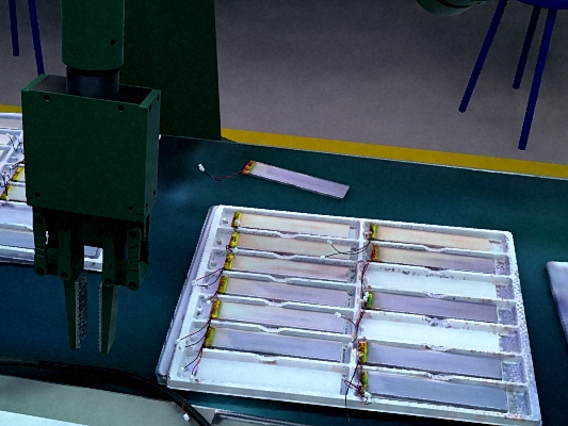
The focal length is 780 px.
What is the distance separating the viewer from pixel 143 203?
1.893 ft

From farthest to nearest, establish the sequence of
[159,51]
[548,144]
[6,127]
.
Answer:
[548,144] > [159,51] > [6,127]

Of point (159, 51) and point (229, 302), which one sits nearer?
point (229, 302)

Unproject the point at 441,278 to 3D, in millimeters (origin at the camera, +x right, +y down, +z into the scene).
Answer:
(158, 66, 784)

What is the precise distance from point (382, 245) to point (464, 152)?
4.907 ft

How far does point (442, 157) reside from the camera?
2217mm

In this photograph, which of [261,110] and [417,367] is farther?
[261,110]

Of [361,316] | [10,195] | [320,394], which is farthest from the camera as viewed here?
[10,195]

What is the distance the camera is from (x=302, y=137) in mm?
2282

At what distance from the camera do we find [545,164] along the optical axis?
2.195 meters

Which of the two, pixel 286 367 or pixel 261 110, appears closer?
pixel 286 367

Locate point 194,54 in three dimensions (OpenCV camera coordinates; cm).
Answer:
(-13.4, -23.7, 116.2)

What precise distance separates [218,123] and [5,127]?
1.352 ft

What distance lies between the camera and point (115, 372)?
68.6cm

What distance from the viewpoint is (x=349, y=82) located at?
2522mm

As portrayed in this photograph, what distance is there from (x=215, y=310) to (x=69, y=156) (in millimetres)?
236

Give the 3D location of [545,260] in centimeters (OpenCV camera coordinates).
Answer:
(27.3, 5.0, 81.9)

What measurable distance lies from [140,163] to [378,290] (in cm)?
30.2

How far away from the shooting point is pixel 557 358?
72.1cm

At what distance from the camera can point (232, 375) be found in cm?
68.4

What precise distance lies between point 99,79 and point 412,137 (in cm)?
182.3

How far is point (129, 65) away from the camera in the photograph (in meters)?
1.134

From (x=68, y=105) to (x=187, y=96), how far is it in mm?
645
